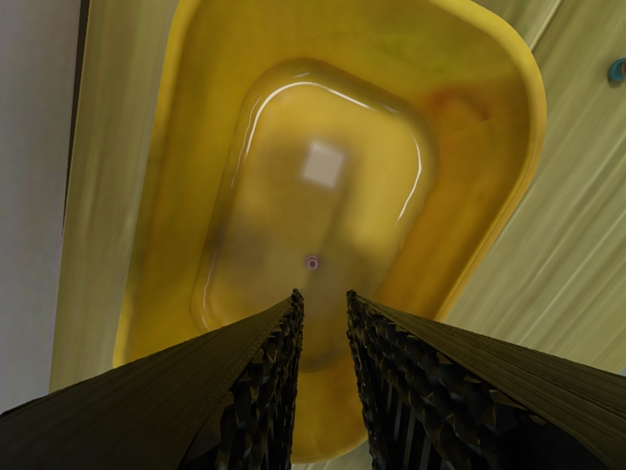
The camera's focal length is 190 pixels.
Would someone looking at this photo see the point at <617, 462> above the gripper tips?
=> no
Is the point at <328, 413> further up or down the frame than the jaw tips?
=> down
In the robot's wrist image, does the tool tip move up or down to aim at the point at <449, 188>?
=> up
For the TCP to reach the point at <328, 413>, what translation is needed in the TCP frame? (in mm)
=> right by 5 mm, down by 88 mm and forward by 16 mm
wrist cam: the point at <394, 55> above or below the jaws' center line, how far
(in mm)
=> up by 110 mm
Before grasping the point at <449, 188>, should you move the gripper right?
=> yes
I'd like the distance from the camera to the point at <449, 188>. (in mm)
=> 106 mm
